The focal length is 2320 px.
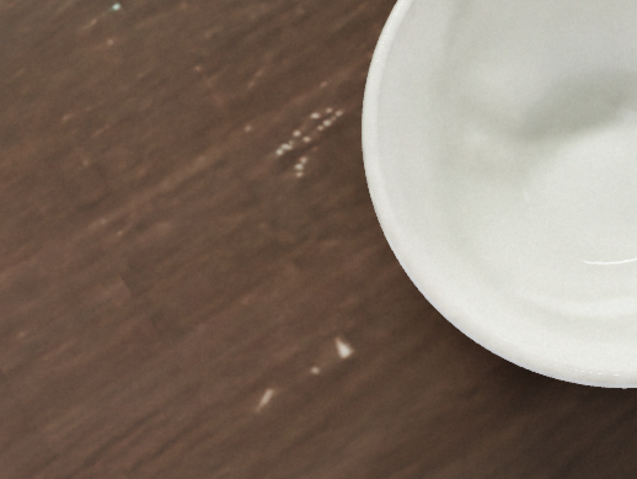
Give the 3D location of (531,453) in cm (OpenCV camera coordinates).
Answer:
(5.3, 5.3, 57.3)

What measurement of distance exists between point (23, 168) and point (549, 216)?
0.14 meters

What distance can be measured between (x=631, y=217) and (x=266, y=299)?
93mm

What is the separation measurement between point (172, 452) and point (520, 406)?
8.8 cm

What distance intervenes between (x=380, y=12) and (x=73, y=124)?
8.4 cm

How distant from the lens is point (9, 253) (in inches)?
23.27

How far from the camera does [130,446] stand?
581 millimetres

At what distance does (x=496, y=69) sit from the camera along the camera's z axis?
569 millimetres

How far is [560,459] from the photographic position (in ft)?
1.88

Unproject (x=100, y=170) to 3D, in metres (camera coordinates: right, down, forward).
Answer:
(-0.056, -0.018, 0.592)

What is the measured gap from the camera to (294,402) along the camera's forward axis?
0.58 m

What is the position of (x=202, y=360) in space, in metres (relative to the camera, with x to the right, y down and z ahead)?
(-0.029, 0.030, 0.583)

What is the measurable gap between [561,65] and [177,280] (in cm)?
11.0

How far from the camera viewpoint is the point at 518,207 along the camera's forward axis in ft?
1.88

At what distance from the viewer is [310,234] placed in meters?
0.59

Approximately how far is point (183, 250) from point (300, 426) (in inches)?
2.12

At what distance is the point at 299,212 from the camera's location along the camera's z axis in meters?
0.59

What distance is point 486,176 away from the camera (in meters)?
0.57
